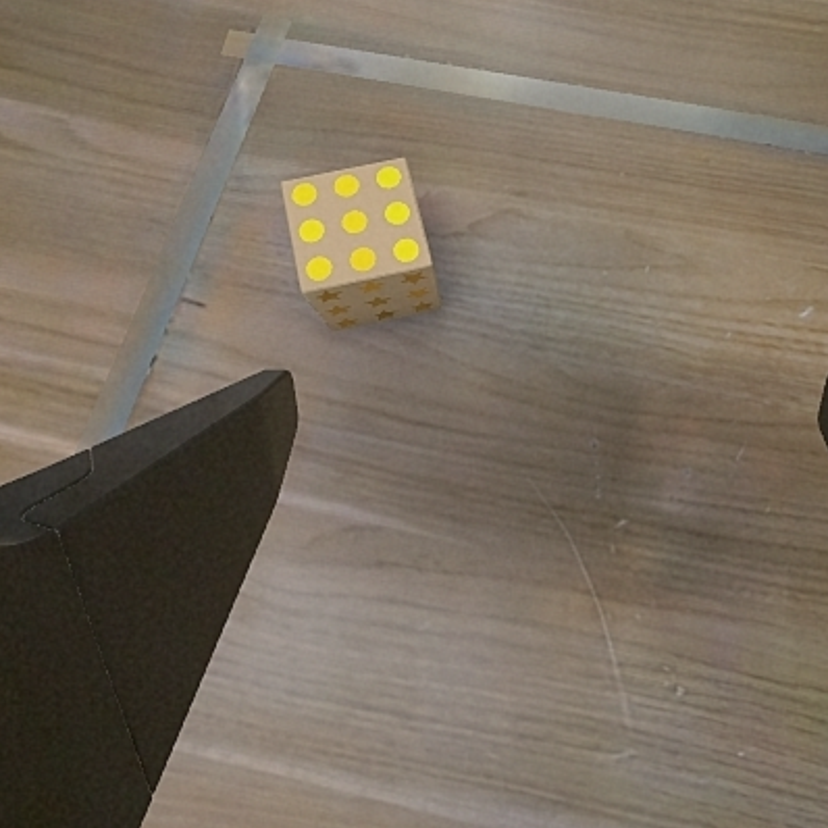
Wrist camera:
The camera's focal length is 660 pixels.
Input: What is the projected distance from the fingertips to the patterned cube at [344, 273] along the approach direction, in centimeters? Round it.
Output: 17 centimeters along the approach axis.
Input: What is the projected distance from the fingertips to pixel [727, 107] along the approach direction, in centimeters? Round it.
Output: 30 centimeters along the approach axis.
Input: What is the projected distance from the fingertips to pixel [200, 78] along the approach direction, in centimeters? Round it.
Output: 31 centimeters along the approach axis.
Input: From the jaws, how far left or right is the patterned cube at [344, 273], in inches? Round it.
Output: From here, 3 inches to the left.
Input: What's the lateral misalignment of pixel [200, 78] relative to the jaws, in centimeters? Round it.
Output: Around 18 centimeters to the left.
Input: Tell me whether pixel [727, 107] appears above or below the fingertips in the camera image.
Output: In the camera image, pixel [727, 107] is above the fingertips.
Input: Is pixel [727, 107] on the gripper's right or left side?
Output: Right, no doubt.
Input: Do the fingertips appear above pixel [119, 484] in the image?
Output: Yes.
